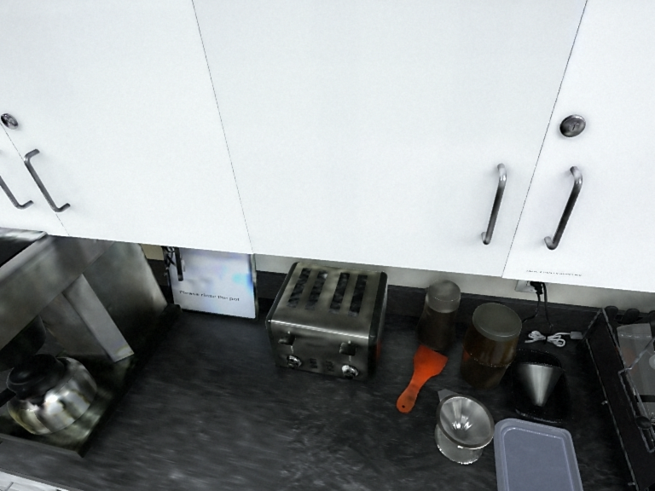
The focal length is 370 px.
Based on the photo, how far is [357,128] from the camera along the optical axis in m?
0.458

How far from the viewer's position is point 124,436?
857 mm

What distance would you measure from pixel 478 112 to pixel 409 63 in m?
0.095

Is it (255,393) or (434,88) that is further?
(255,393)

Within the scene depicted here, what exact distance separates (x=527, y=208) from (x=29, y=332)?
35.96 inches

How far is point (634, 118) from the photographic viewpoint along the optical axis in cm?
38.7

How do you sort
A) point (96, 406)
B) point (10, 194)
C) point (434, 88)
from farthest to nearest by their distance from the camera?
point (96, 406), point (10, 194), point (434, 88)

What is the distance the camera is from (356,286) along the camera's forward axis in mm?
933

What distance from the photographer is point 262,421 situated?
0.865 meters

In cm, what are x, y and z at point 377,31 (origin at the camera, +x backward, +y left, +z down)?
(-38.9, -5.3, -22.5)

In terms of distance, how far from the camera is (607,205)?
449mm

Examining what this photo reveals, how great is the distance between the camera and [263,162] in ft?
1.696

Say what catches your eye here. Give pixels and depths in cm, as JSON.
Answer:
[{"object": "black dish rack", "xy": [613, 390], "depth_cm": 76.7}, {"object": "toaster", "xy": [315, 318], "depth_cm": 86.0}, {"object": "steel coffee carafe", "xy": [62, 381], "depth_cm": 83.1}, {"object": "silver metal funnel", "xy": [544, 375], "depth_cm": 82.6}, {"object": "dark cylinder", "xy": [437, 326], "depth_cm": 94.9}, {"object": "brown canister", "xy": [488, 343], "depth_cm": 79.0}]

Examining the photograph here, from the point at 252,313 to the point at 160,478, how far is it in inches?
17.69

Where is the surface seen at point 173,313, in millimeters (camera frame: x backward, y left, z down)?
(-1107, 462, 203)

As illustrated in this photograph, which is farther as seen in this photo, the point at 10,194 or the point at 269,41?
the point at 10,194

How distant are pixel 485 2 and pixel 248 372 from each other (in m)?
0.913

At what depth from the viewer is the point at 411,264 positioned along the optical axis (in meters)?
0.571
